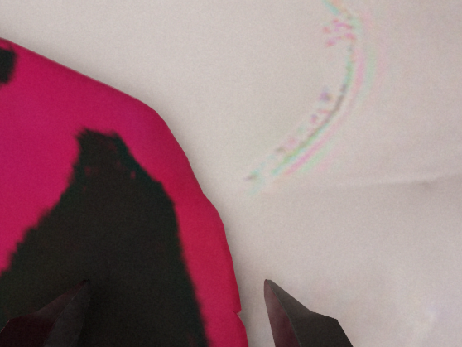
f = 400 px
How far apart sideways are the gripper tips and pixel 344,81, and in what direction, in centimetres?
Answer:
Right by 8.5 cm
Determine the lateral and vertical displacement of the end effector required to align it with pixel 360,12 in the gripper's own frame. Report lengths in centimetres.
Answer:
Right by 10.2 cm, then up by 10.3 cm
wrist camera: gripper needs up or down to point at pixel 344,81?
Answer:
Up
